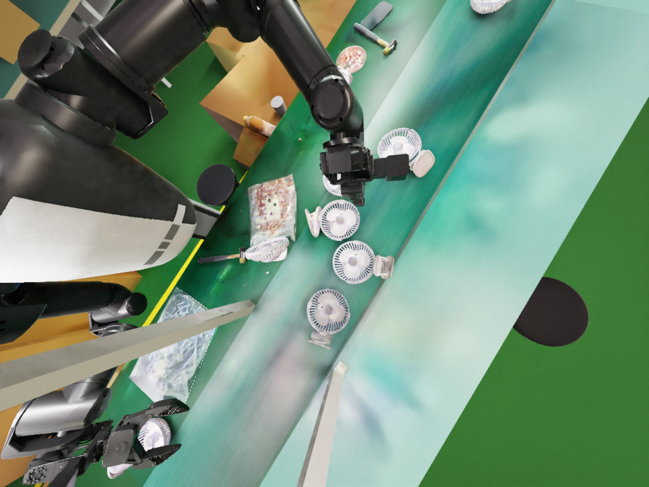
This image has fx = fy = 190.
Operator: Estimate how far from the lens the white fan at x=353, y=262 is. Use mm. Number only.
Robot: 664
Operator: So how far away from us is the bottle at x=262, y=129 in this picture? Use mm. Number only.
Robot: 1014
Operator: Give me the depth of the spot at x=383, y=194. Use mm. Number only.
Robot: 741
